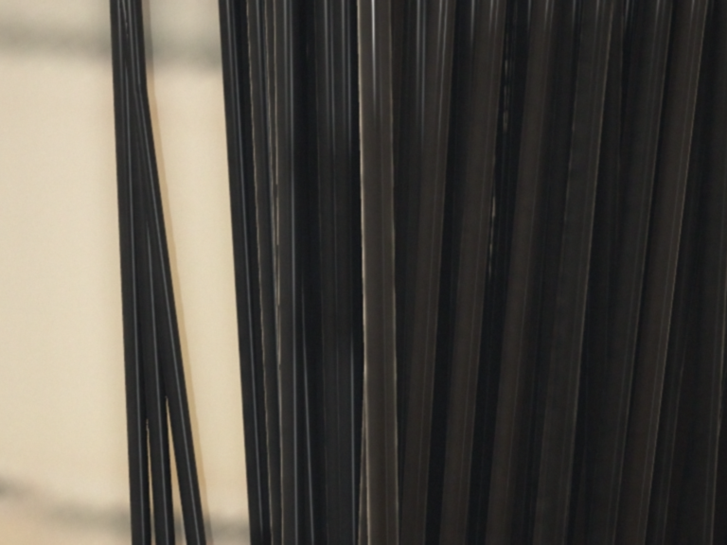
From the camera, how far is the black spoke at (x=378, y=405), in centimeters? A rough figure will do.
Answer: Its depth is about 9 cm.
Camera-to-spot at (x=326, y=255) range, in centimeters? A rough figure will do.
Answer: The spot at (x=326, y=255) sits about 11 cm away.
Camera-to-spot at (x=398, y=72) range, in centimeters? A rough figure will do.
Answer: Roughly 10 cm.
